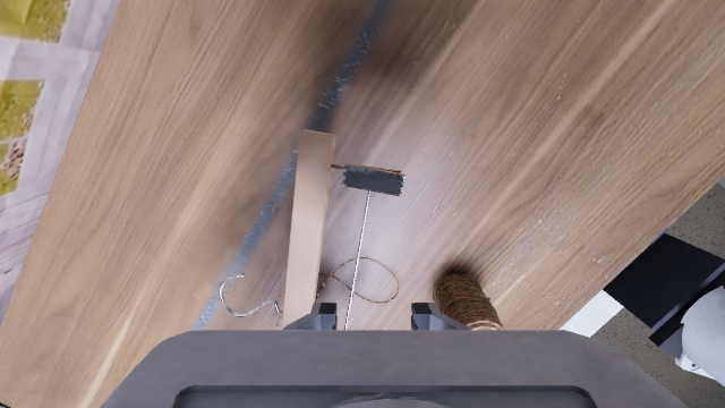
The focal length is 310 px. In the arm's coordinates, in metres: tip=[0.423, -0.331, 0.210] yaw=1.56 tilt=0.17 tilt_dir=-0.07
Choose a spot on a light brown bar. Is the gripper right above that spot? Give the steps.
Light brown bar: at (300, 304)
Where the gripper would land: (369, 201)
Offset right in the image ~ -0.066 m
Offset up in the image ~ -0.054 m
Image right, in the arm's axes = (cos(yaw), sin(yaw)) = (cos(1.56), sin(1.56)) = (0.011, 1.000)
Image up, in the arm's axes = (-sin(yaw), cos(yaw)) = (-1.000, 0.011)
Move = offset right * image right + offset up * image up = -0.066 * (0.011, 1.000) + (-0.054) * (-1.000, 0.011) = (0.053, -0.067) m
Goal = tip + move = (0.423, -0.331) + (0.053, -0.067) = (0.476, -0.398) m
Length of the move = sqrt(0.053**2 + (-0.067)**2) = 0.085 m
Lined up (within 0.02 m)? 0.085 >= 0.02, so no
